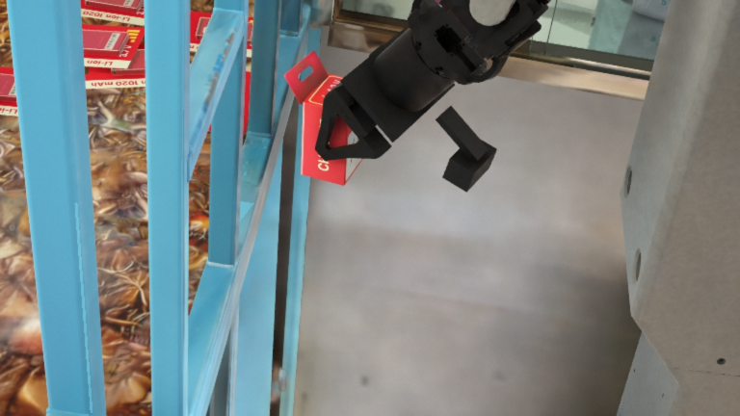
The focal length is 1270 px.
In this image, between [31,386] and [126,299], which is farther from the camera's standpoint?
[126,299]

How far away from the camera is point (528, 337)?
206.7 centimetres

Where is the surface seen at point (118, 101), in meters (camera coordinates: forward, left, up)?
(1.244, 0.245, 0.104)

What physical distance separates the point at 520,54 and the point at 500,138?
1.266 ft

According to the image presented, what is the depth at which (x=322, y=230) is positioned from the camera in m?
1.983

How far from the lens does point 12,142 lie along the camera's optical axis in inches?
46.42

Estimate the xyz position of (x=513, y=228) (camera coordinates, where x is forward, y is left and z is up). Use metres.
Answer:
(1.932, -0.217, -0.031)

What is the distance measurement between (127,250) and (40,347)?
12.8 centimetres

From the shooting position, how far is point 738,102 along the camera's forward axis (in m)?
0.942

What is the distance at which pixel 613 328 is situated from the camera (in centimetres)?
203.2

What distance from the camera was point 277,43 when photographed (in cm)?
115.0

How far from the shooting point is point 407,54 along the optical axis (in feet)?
3.295

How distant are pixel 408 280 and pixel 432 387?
0.796 feet

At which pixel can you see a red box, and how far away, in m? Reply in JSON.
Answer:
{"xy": [310, 100], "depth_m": 1.083}

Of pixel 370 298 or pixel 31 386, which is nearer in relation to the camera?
pixel 31 386

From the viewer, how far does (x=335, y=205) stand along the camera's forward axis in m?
1.949

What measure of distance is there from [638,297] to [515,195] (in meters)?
0.823

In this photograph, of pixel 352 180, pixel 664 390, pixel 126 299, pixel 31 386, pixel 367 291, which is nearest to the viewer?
pixel 31 386
